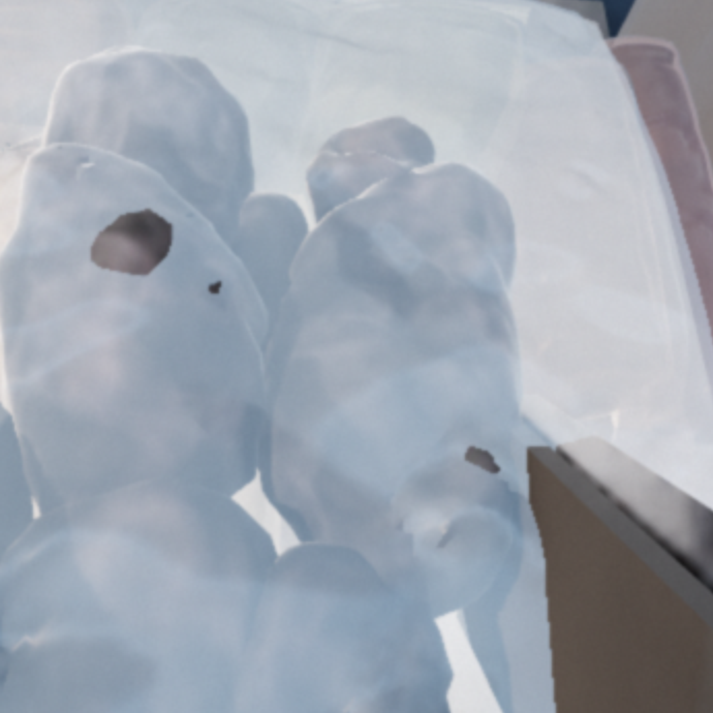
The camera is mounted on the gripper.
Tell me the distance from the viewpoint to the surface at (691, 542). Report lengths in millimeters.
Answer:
approximately 46 millimeters
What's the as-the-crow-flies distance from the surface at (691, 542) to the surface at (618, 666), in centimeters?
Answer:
approximately 0.9 centimeters
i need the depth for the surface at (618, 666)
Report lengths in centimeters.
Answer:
approximately 4.6 centimeters
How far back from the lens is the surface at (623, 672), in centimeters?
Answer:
approximately 4.6 centimeters
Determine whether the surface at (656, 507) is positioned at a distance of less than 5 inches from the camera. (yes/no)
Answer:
yes
